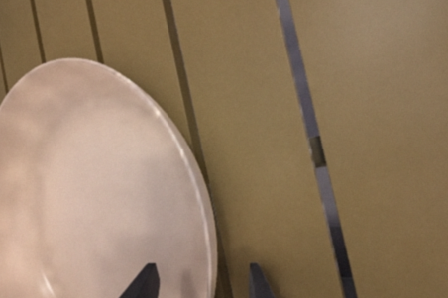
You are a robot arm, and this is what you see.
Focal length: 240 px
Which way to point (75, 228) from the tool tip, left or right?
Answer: Left
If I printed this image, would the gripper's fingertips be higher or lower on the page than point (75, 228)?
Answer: Lower
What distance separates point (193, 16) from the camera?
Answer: 4.7 inches
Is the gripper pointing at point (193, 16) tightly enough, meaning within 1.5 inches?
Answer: No
